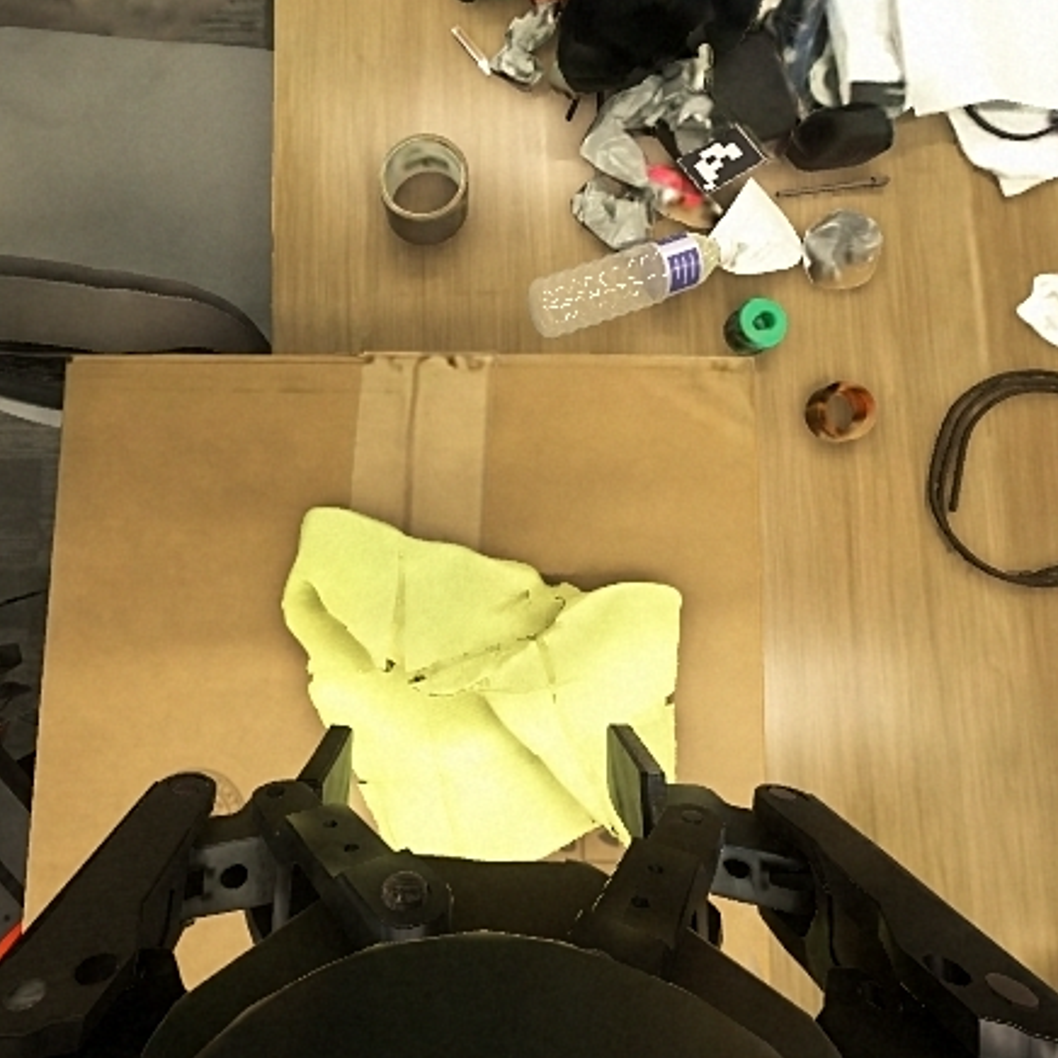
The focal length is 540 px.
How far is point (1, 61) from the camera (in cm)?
71.5
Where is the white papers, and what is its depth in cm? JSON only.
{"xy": [1010, 149], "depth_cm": 55.5}
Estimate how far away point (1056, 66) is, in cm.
54.4
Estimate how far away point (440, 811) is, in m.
0.233
